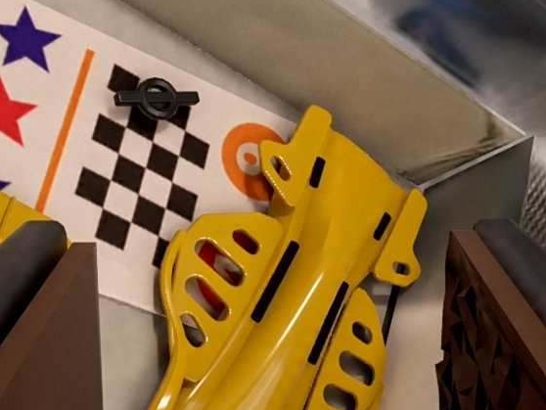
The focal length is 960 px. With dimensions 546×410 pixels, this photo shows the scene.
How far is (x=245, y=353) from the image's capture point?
8.57 inches

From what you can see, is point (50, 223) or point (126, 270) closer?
point (50, 223)

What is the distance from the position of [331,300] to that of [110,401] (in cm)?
5.6

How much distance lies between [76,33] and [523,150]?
0.12 meters

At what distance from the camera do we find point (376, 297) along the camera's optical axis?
0.838 feet

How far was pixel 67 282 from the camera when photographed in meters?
0.07

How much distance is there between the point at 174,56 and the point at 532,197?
0.391ft

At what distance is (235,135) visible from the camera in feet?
0.81

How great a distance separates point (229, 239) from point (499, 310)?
16.3 centimetres

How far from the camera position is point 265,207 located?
0.24 m

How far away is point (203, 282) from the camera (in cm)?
22.7

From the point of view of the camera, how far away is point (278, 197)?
9.44 inches

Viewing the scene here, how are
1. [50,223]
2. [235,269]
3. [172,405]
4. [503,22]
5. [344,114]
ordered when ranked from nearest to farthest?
1. [50,223]
2. [172,405]
3. [235,269]
4. [344,114]
5. [503,22]

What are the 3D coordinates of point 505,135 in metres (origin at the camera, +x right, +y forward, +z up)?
(0.062, 0.253, 0.018)

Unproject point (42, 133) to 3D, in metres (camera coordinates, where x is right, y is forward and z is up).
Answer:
(-0.052, 0.218, 0.016)

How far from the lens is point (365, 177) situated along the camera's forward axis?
0.823ft

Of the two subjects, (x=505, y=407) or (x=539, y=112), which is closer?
(x=505, y=407)
